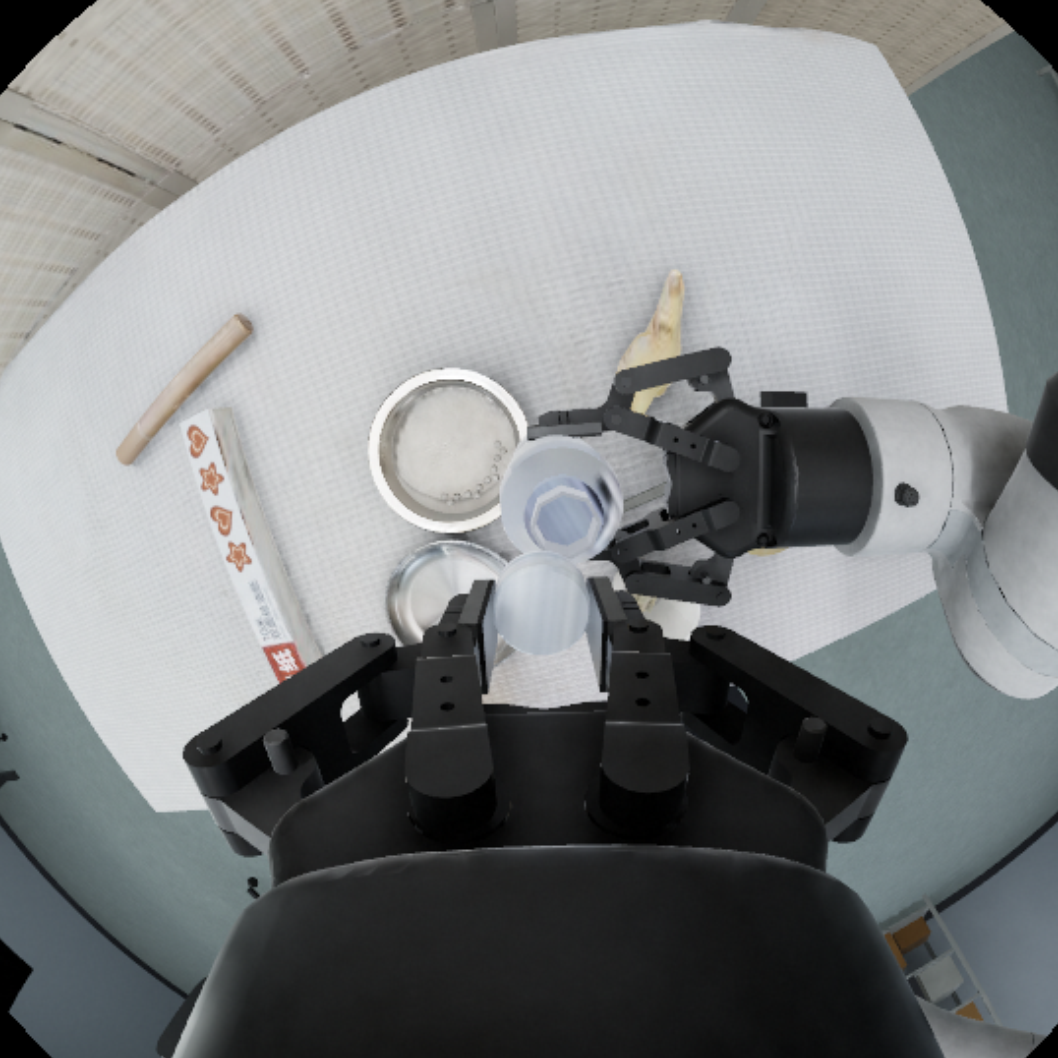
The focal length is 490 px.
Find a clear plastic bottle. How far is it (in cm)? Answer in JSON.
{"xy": [545, 492], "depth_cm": 18.6}
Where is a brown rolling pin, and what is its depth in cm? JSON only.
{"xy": [154, 419], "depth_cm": 38.1}
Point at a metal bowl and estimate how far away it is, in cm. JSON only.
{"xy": [480, 382], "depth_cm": 36.9}
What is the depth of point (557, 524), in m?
0.190
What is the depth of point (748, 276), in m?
0.373
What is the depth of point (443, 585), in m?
0.460
